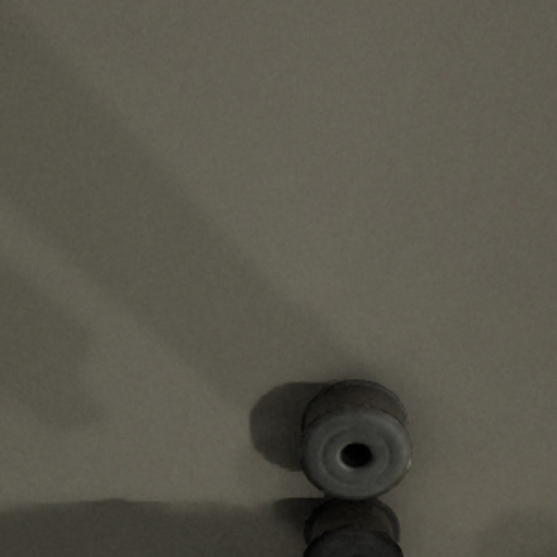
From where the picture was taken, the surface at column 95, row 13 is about 107mm away.
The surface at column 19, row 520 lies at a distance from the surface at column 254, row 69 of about 110mm.
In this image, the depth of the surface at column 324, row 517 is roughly 130mm.
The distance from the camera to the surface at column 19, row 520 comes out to 142mm.
